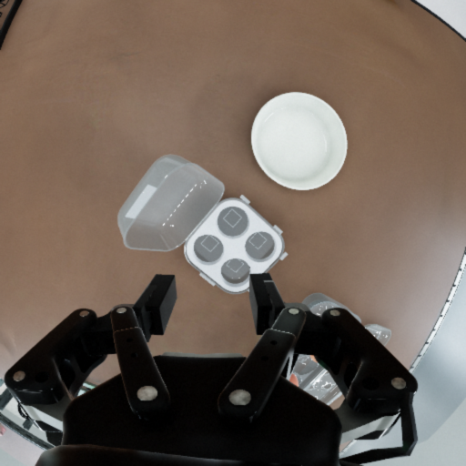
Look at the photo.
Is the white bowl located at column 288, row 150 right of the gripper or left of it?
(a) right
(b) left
(a)
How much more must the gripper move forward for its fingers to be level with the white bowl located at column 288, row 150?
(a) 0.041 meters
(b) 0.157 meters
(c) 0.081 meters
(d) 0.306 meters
(b)
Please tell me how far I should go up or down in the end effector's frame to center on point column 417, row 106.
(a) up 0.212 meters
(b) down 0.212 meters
(a)
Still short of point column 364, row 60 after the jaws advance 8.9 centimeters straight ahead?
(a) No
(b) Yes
(b)
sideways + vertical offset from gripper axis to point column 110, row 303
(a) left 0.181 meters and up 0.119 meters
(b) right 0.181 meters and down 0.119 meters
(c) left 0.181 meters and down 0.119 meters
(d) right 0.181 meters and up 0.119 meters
(c)
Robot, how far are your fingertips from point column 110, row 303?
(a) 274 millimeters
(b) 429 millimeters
(a)
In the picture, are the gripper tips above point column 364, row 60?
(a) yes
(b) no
(b)
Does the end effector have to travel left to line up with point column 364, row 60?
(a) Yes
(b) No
(b)
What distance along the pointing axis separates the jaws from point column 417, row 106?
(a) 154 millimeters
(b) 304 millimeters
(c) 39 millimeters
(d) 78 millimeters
(a)
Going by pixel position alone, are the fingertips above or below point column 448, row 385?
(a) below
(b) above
(b)
